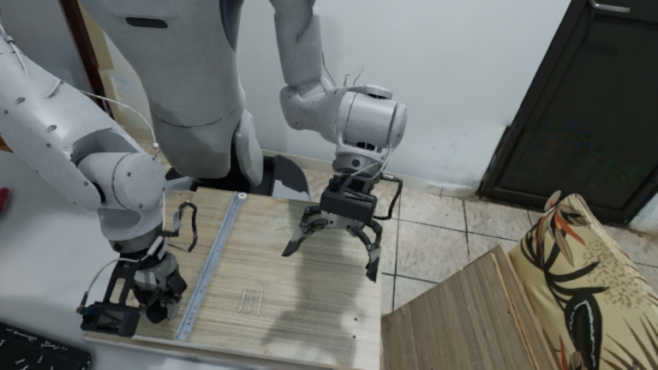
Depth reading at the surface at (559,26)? 1562 millimetres
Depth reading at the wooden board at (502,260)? 834 millimetres
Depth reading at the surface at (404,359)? 914 millimetres
